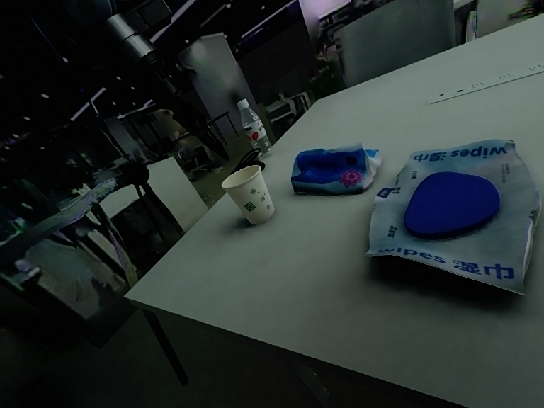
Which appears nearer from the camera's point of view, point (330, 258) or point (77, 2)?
point (330, 258)

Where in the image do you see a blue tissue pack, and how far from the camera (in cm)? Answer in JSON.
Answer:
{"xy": [319, 165], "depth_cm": 41.4}

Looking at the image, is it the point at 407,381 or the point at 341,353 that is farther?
the point at 341,353

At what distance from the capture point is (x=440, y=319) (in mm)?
167

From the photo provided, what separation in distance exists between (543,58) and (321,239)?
0.622 metres

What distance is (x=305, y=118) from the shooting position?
3.110ft

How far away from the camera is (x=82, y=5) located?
11.24 inches

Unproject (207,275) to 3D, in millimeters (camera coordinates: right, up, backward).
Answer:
(-95, -105, -334)

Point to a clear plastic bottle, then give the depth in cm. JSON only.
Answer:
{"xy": [253, 130], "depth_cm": 66.6}

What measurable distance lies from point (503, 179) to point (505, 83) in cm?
36.6

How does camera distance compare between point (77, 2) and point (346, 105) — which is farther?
point (346, 105)

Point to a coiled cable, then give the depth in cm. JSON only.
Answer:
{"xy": [258, 162], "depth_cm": 68.5}

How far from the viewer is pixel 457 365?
143 mm

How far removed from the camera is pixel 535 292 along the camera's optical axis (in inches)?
6.20

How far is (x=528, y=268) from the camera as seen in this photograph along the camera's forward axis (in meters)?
0.171

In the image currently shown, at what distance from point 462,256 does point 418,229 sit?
4.2cm

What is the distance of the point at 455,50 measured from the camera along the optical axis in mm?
830

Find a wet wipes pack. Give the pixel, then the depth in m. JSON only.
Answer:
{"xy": [438, 200], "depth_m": 0.243}

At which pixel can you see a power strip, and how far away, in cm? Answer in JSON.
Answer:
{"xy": [520, 75], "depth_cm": 43.5}

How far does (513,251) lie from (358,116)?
580 mm

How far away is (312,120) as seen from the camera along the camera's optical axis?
86.3cm

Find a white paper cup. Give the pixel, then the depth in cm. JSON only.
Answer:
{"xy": [254, 206], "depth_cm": 37.4}

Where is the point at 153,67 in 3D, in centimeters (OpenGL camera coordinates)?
(-18.2, 20.9, -34.5)
